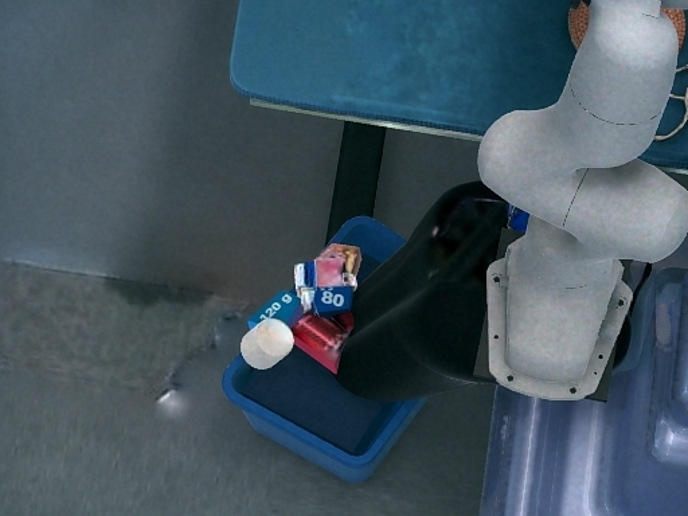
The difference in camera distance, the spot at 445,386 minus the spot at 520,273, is 50 cm.
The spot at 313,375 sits 362 cm from the camera.
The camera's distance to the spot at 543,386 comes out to 304 cm.
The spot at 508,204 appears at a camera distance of 336 cm.
